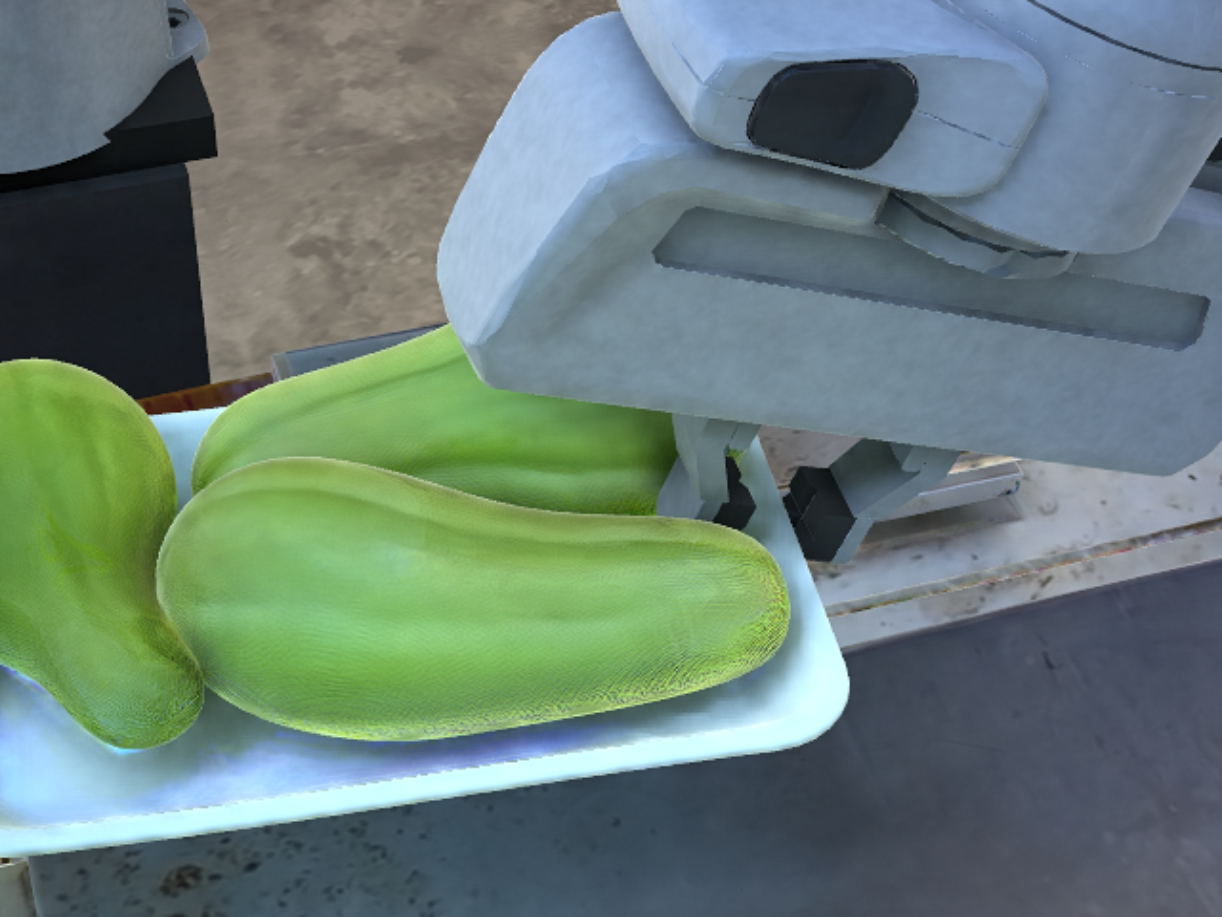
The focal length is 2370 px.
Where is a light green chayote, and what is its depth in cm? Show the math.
Location: (319, 566)
Edges: (156, 568), (755, 668)
Span in pixels = √((755 - 156)² + (668 - 568)²) = 607 px
Actual span ≈ 13.4 cm
Depth = focal length × actual span / span in pixels = 2370 × 13.4 / 607 = 52.3 cm
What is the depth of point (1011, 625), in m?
0.686
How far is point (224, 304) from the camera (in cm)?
224.4
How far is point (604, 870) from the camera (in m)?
0.622
